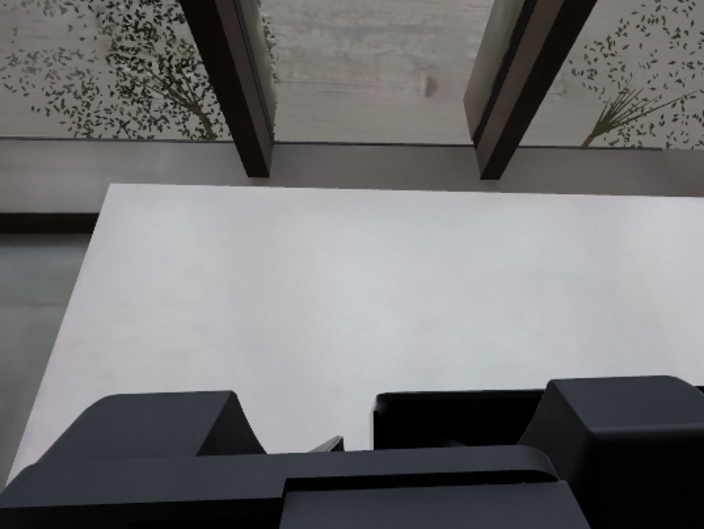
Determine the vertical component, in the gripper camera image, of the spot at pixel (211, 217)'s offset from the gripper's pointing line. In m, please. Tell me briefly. Target offset 0.028 m up.
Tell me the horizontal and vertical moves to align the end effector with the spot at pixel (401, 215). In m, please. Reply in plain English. 0.025 m to the right and 0.024 m up to line up with the spot at pixel (401, 215).
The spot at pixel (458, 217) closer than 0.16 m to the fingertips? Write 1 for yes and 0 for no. 0
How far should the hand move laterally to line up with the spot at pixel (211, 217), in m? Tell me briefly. Close to 0.160 m to the left.
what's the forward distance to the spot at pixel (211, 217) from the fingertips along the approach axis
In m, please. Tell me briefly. Something like 0.241 m.
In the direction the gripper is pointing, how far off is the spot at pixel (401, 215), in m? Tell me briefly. The spot at pixel (401, 215) is 0.252 m ahead.
